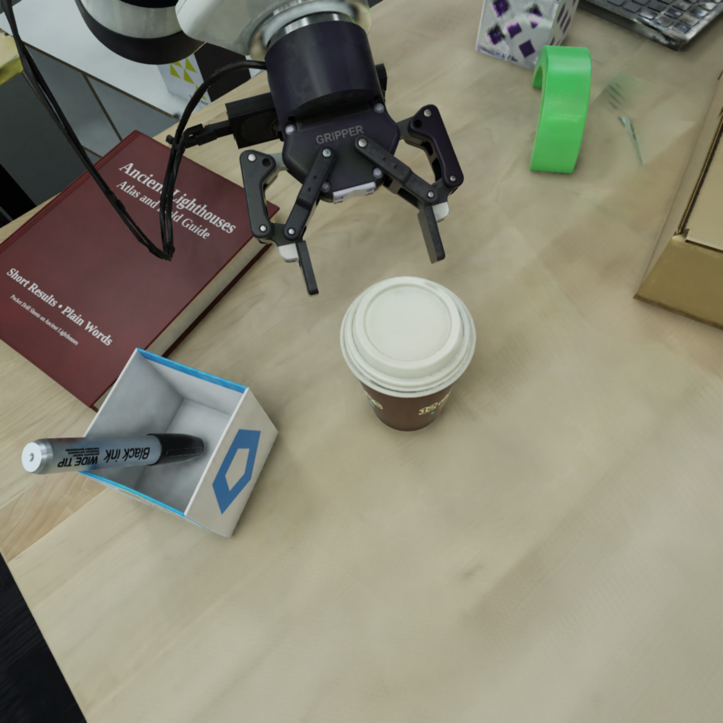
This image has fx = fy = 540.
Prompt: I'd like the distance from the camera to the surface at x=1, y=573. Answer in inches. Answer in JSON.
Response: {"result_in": 49.7}

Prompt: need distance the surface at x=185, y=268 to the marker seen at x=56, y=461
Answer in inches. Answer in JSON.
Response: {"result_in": 8.6}

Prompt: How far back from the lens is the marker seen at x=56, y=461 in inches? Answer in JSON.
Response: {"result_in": 12.4}

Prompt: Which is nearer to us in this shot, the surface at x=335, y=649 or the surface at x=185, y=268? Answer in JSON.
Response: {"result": "surface at x=335, y=649"}

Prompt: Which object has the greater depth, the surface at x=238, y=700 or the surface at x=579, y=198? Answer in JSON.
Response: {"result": "surface at x=579, y=198"}

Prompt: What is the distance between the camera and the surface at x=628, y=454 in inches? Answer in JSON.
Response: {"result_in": 16.4}

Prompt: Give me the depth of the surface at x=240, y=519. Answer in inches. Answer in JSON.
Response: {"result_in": 16.3}

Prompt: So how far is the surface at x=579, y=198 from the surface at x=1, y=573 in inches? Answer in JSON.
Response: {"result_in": 56.8}

